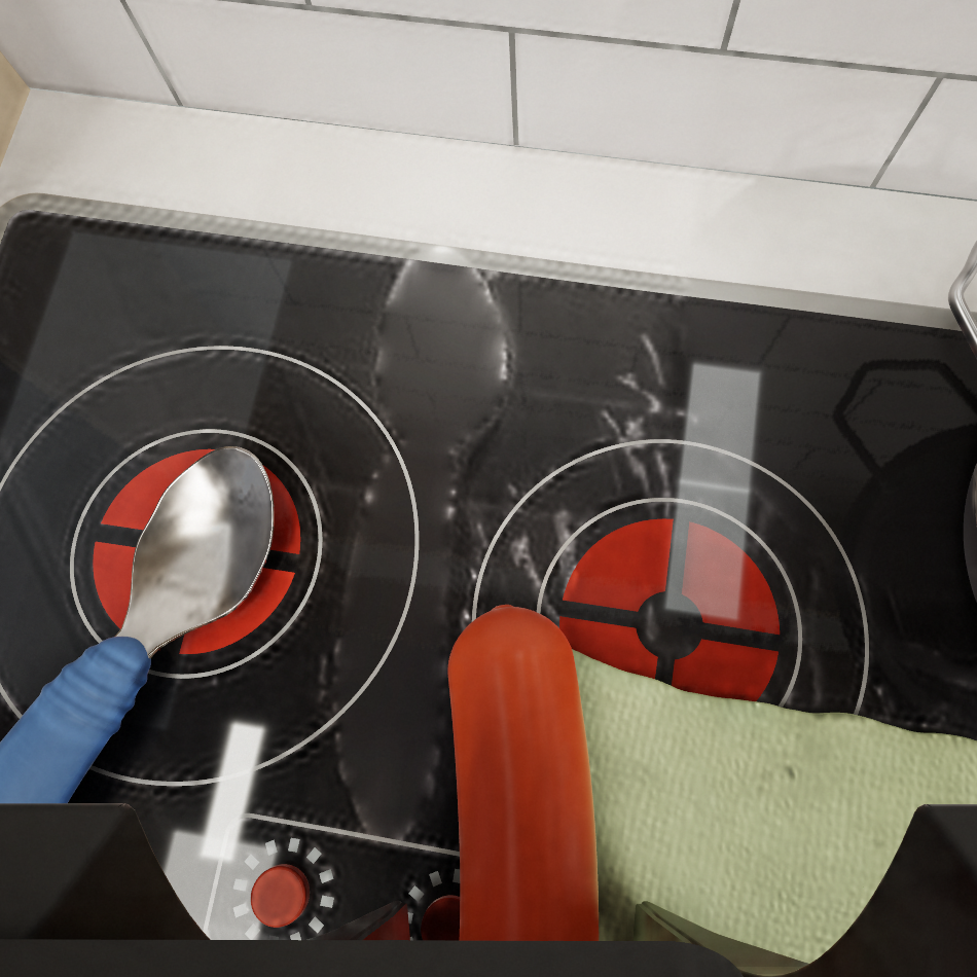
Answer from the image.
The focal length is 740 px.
gripper advance to level with the spoon (cm): 1.5
pre-approach gripper alignment for the spoon (cm): left 9.6, up 3.2
fingertip distance (the spot at pixel 505,393) (cm): 12.0
